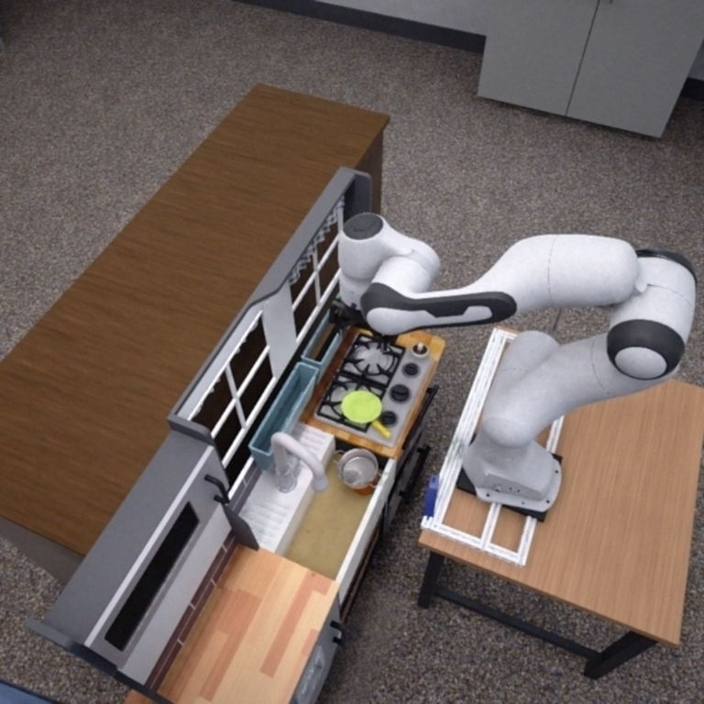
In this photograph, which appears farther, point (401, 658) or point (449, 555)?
point (401, 658)

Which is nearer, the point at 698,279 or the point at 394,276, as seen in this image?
the point at 394,276

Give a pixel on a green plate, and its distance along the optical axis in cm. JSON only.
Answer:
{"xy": [366, 401], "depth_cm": 161.0}

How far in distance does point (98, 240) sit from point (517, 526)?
212.8 centimetres

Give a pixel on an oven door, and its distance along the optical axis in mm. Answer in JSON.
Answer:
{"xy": [414, 457], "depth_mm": 2018}

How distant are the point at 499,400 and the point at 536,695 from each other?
1.014 metres

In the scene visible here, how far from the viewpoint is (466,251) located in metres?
2.692

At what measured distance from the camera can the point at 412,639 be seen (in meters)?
1.811

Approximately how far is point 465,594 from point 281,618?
2.405 ft

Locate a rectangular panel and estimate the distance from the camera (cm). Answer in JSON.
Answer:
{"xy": [140, 588], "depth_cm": 95.1}

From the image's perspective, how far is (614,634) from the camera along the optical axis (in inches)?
71.35

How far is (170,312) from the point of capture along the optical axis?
5.033 ft

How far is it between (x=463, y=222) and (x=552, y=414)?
5.841ft

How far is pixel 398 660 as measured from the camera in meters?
1.779

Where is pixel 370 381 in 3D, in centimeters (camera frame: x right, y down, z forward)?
(4.8, 7.6, 166.3)

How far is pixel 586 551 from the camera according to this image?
141.9 cm

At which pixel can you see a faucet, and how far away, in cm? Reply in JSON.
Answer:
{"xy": [302, 453], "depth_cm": 129.2}

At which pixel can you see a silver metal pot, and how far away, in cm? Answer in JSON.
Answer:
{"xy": [361, 474], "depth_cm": 157.2}

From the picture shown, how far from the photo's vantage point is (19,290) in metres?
2.593

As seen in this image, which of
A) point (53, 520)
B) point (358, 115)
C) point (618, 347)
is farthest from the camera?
point (358, 115)

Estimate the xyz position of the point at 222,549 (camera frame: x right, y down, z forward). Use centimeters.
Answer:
(-27.0, 41.1, 134.9)

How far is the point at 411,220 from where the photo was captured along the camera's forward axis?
2806mm
